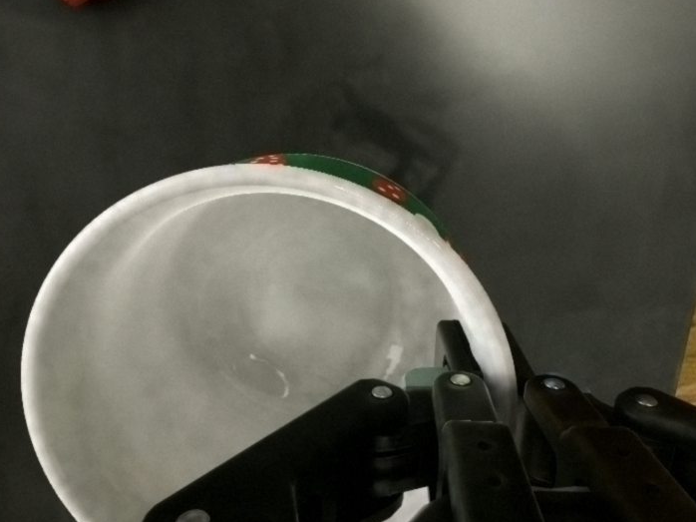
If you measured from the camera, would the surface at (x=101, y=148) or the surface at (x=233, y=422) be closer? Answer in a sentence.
The surface at (x=233, y=422) is closer to the camera.

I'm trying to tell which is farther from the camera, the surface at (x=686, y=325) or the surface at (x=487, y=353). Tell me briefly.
The surface at (x=686, y=325), by depth.

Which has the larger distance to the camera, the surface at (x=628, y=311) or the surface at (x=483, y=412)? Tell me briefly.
The surface at (x=628, y=311).

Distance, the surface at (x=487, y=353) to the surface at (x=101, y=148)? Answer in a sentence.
It comes to 8.7 inches.

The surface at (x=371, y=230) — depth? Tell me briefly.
Roughly 7.9 inches.

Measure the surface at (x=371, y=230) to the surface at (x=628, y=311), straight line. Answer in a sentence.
It's about 6.0 inches.

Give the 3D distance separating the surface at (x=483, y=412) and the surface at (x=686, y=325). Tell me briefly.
8.4 inches

